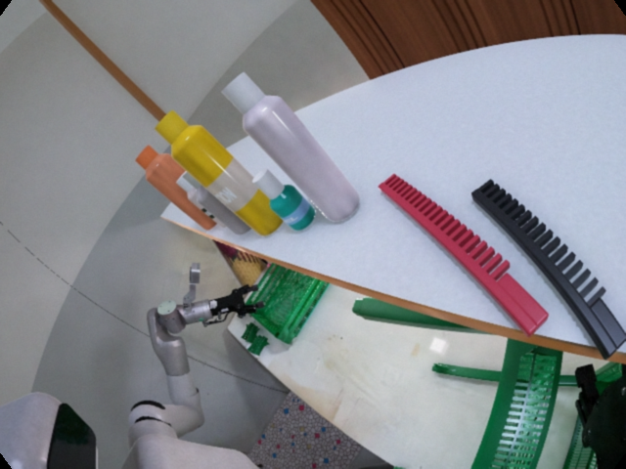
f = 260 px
distance camera to the teal bottle near (297,219) (millimeters):
197
Distance (the pale cylindrical container near (332,191), the black comb near (599,312)) (millimeters):
154
straight-line distance the point at (281,202) to the green plastic organizer near (536,371) (millimeters):
252
measured depth of the green plastic organizer near (536,371) (millimeters):
139
sensor-to-pale cylindrical container near (332,191) distance (millimeters):
164
front-most of the point at (281,202), the red comb near (503,289):
red comb near (503,289)
larger camera distance the green plastic container near (301,313) or the black comb near (599,312):
green plastic container
